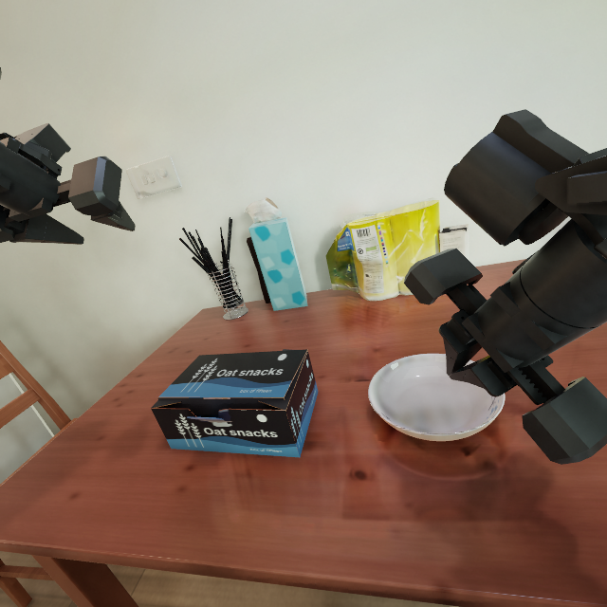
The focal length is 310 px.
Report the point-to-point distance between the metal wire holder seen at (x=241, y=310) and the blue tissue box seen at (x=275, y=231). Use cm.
30.5
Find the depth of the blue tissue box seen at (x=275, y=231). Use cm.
86.6
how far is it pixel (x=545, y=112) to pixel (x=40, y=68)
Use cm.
140.0
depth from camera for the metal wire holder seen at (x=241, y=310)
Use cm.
103.3
